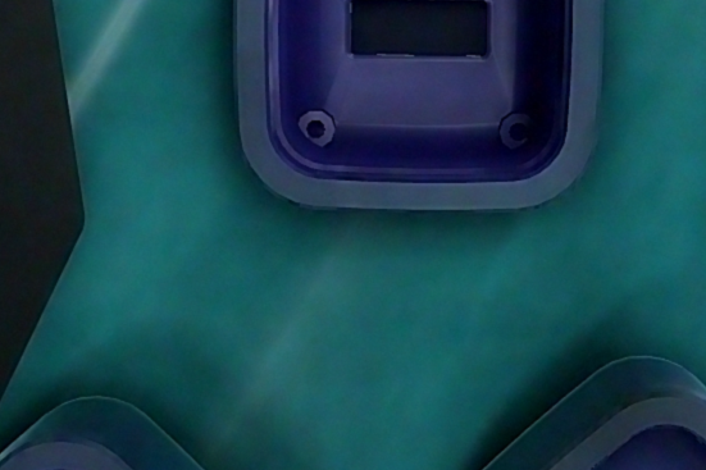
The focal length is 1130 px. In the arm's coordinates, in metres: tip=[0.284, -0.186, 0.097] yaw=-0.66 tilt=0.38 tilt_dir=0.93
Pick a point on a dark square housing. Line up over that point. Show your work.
Dark square housing: at (464, 86)
Going straight down, the gripper lands at: (406, 63)
Offset right in the picture ≈ 0.005 m
Offset up in the picture ≈ -0.002 m
Picture right, in the arm's axes = (cos(yaw), sin(yaw)) = (cos(-0.66), sin(-0.66)) = (0.790, -0.613)
Picture up, in the arm's axes = (-sin(yaw), cos(yaw)) = (0.613, 0.790)
Move = offset right × picture right + offset up × picture up = 0.005 × (0.790, -0.613) + (-0.002) × (0.613, 0.790) = (0.003, -0.005) m
New position = tip + move = (0.284, -0.186) + (0.003, -0.005) = (0.287, -0.191) m
Distance to move = √(0.003² + (-0.005)²) = 0.006 m
Lined up to begin with (within 0.02 m)? 0.006 < 0.02, so yes
